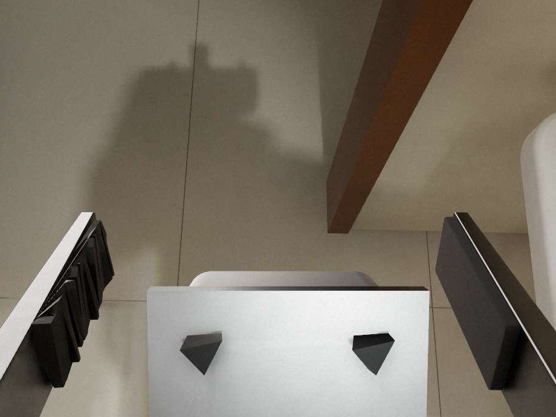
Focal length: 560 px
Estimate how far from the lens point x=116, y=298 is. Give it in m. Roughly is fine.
1.3 m

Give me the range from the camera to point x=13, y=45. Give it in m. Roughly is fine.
1.5 m

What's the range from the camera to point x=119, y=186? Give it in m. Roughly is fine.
1.4 m

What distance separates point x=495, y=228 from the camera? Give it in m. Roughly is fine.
1.3 m

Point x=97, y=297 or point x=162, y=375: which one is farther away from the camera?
point x=97, y=297

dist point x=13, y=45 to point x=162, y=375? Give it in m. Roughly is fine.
1.7 m

